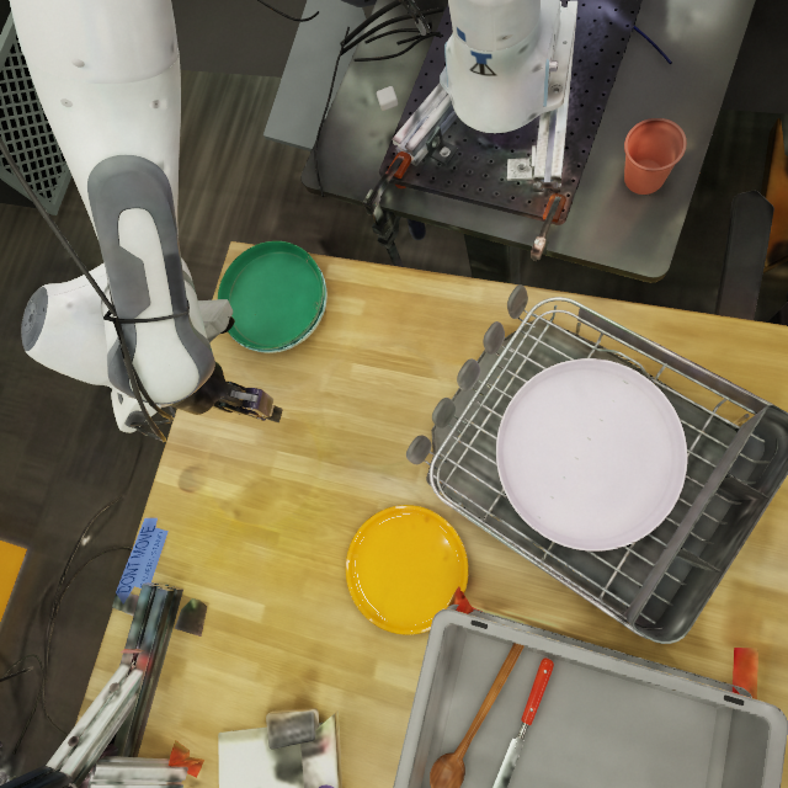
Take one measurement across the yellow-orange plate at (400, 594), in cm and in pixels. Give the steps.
True size ~ 18.0 cm
Opposite edges: (361, 612), (449, 522)
Size in pixels = sqrt((449 - 361)**2 + (612 - 522)**2) = 126 px
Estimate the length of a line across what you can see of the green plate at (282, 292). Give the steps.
True size ~ 17.8 cm
Opposite edges: (257, 245), (286, 344)
Size in pixels = sqrt((286 - 257)**2 + (344 - 245)**2) = 103 px
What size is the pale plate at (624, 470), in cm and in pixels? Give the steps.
True size ~ 24.7 cm
Opposite edges: (591, 358), (591, 551)
Size in pixels = 551 - 358 = 193 px
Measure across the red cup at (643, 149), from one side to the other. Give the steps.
True size ~ 7.6 cm
Opposite edges: (626, 137), (671, 169)
Size in pixels = sqrt((671 - 626)**2 + (169 - 137)**2) = 55 px
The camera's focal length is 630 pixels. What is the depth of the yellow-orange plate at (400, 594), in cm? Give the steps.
Distance = focal length * true size / size in pixels = 630 * 18.0 / 126 = 90.0 cm
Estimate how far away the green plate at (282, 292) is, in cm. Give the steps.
Distance = focal length * true size / size in pixels = 630 * 17.8 / 103 = 108.9 cm
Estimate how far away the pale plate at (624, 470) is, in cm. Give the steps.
Distance = focal length * true size / size in pixels = 630 * 24.7 / 193 = 80.6 cm
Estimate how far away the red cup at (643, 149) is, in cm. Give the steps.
Distance = focal length * true size / size in pixels = 630 * 7.6 / 55 = 87.1 cm
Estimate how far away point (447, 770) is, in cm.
83.5
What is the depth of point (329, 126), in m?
1.066
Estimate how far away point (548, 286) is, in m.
1.726
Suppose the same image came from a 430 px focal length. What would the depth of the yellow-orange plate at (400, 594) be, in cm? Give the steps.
Distance = focal length * true size / size in pixels = 430 * 18.0 / 126 = 61.4 cm
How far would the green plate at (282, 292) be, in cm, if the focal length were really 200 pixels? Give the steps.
Distance = focal length * true size / size in pixels = 200 * 17.8 / 103 = 34.6 cm
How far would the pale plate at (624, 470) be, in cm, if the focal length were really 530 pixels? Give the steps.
Distance = focal length * true size / size in pixels = 530 * 24.7 / 193 = 67.8 cm
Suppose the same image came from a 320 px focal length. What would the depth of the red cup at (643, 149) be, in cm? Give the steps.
Distance = focal length * true size / size in pixels = 320 * 7.6 / 55 = 44.2 cm
